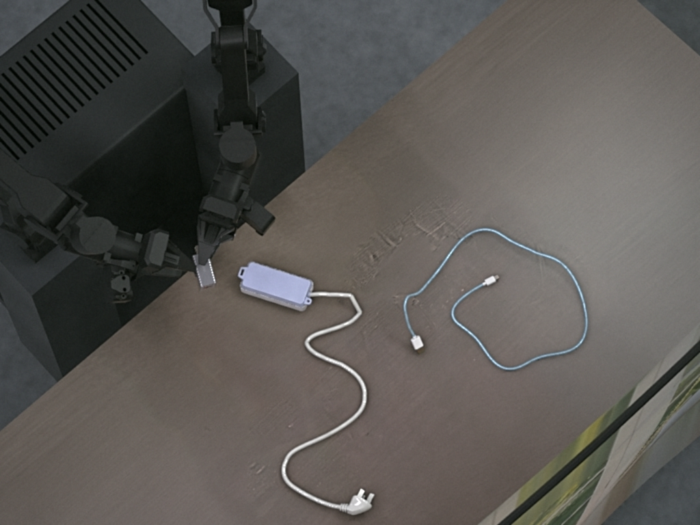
Prompt: From the camera's point of view, is the silver charger adapter @ 208,277 more than 6 m away?
Response: No.

Prompt: What's the spatial distance between pixel 523,431 and the power strip cord @ 309,348?
Response: ~0.37 m.

Prompt: What depth would a depth sensor at the camera report for the power strip cord @ 309,348?
Response: ~4.50 m.

Prompt: quick q: pixel 35,368 farther from cam than the light blue usb charging cable @ 417,346?
Response: Yes.

Prompt: How far from the light blue usb charging cable @ 417,346 is the silver charger adapter @ 208,277?
Response: ~0.37 m.

